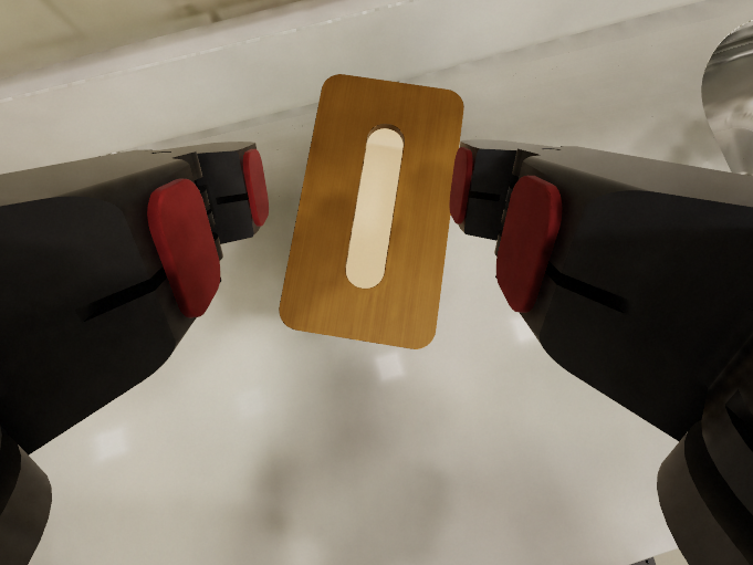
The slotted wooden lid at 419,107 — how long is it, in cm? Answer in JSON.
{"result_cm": 22.0}
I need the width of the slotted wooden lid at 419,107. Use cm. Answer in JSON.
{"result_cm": 12.5}
